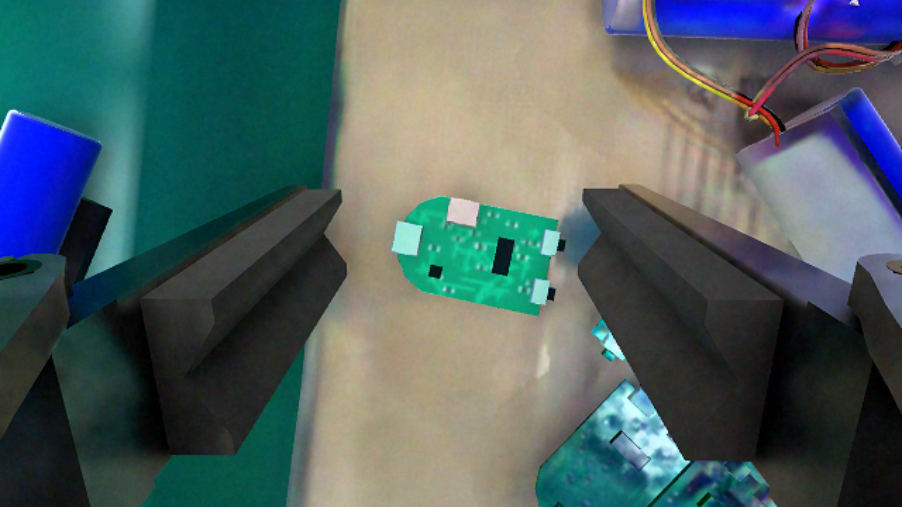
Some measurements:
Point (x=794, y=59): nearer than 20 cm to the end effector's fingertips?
Yes
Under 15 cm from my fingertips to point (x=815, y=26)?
Yes
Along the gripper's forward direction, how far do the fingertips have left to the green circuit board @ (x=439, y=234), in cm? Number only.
1.3
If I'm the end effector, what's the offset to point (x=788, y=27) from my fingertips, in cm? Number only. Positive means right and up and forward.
(7.1, 4.2, 1.3)
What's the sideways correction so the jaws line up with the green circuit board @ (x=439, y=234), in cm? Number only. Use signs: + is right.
-0.6
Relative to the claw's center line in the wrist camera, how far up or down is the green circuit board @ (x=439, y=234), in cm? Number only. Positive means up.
-0.5
